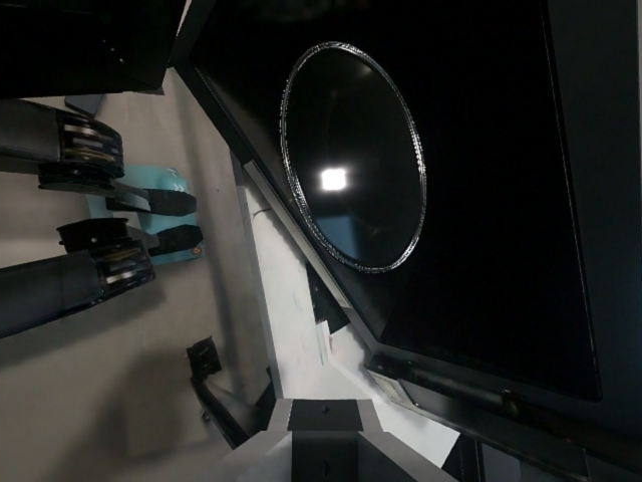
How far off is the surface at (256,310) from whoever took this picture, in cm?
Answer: 115.6 cm or so.
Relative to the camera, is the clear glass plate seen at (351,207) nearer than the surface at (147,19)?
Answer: No.
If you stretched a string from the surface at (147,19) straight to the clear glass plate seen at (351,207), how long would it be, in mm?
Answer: Just about 294 mm.
